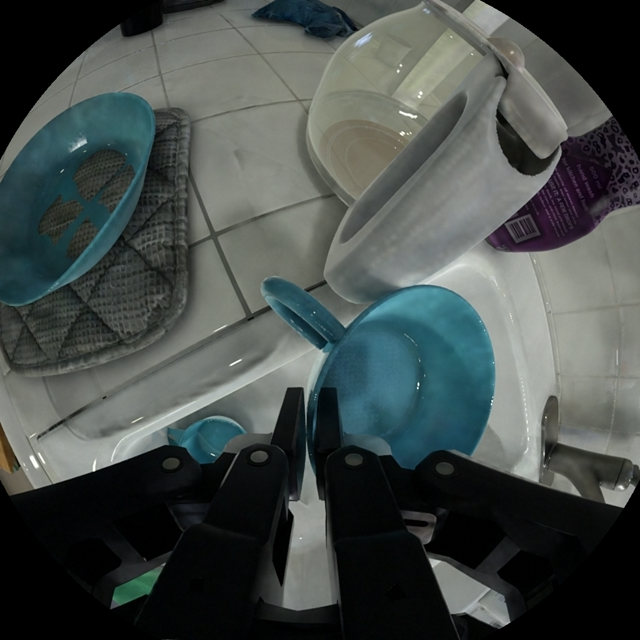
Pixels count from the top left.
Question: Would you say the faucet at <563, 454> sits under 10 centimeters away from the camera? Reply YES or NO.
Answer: NO

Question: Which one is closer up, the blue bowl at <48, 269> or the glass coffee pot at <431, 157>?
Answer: the glass coffee pot

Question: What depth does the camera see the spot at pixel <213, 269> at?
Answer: 13.5 centimeters

